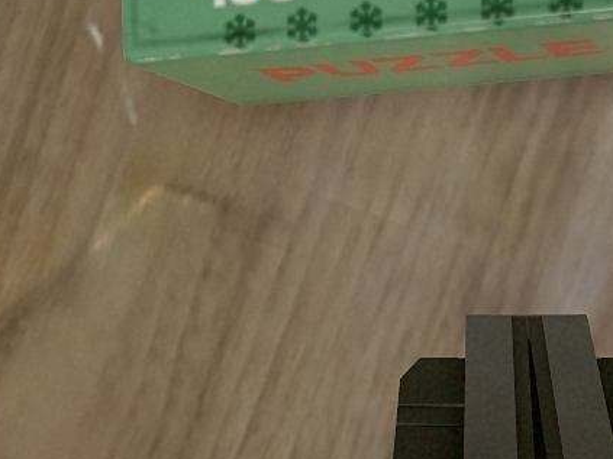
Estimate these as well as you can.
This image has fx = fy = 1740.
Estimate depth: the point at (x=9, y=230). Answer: 36.0 cm.
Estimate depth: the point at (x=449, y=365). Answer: 18.8 cm.
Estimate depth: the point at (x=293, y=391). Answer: 33.6 cm.
